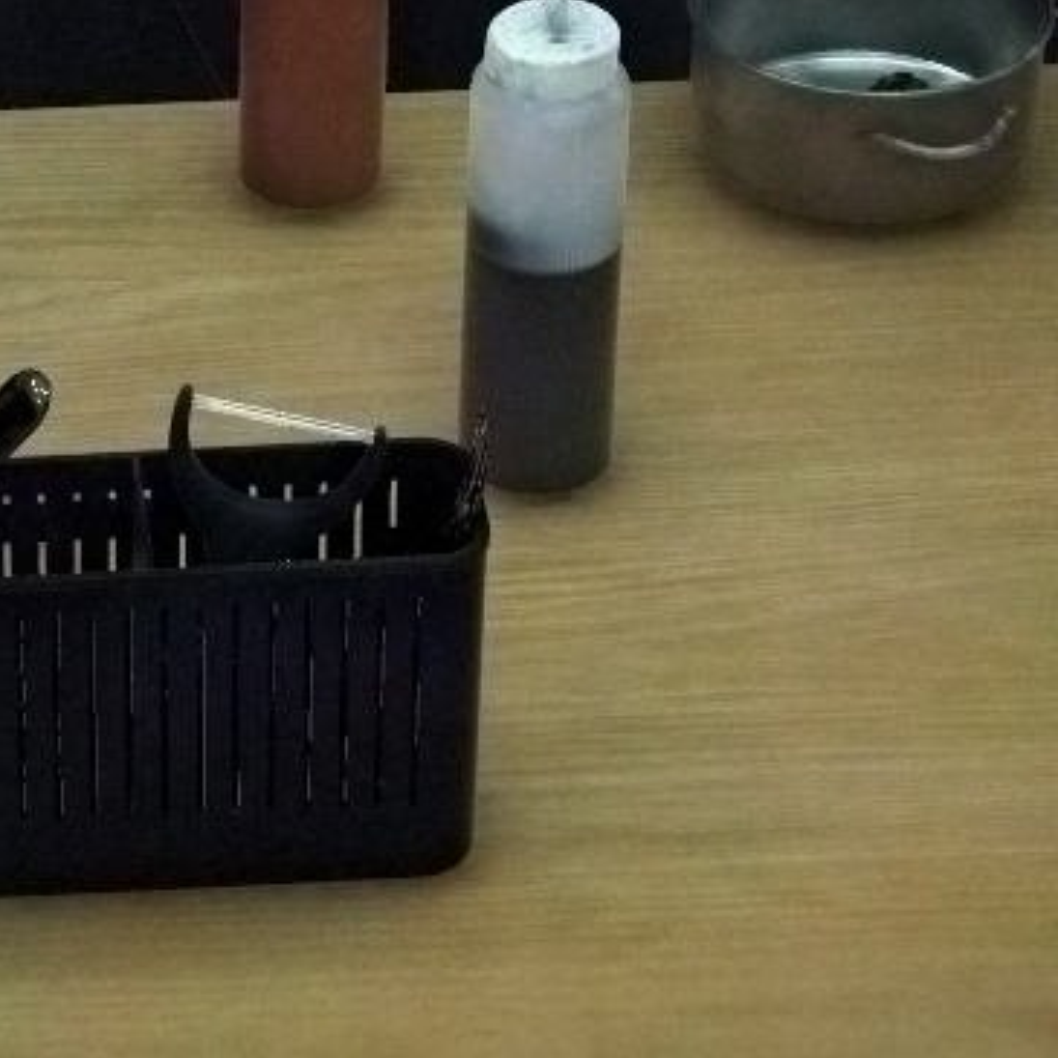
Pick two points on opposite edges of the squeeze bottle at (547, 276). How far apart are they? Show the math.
Real size ≈ 4.7 cm
Edge pixels: (463, 273), (620, 280)
Apparent size = √((620 − 463)² + (280 − 273)²) = 157 px
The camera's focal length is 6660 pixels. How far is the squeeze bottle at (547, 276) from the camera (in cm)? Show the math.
Distance = focal length × real size ÷ apparent size = 6660 × 4.7 ÷ 157 = 199.4 cm
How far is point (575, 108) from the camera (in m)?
1.956
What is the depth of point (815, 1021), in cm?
181.7
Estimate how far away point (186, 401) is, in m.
1.839
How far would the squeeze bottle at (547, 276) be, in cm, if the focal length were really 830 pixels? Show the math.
Distance = focal length × real size ÷ apparent size = 830 × 4.7 ÷ 157 = 24.8 cm
